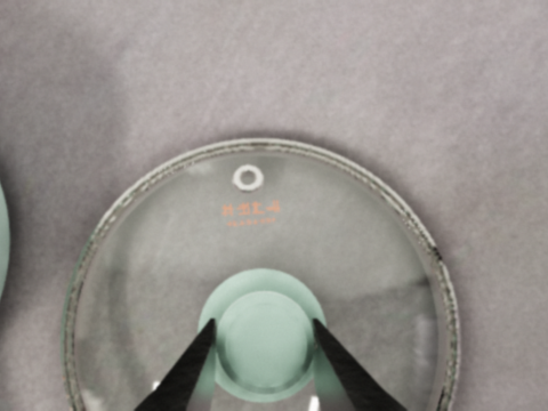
| closer to camera (the surface at (x=55, y=53) vs the surface at (x=332, y=397)) | The surface at (x=332, y=397) |
| camera range gap the surface at (x=94, y=147) over the surface at (x=258, y=296) | 6.2 cm |
| proximity winner the surface at (x=59, y=178) vs the surface at (x=375, y=394) | The surface at (x=375, y=394) |
| the surface at (x=17, y=365) depth (from camera) | 19.7 cm |
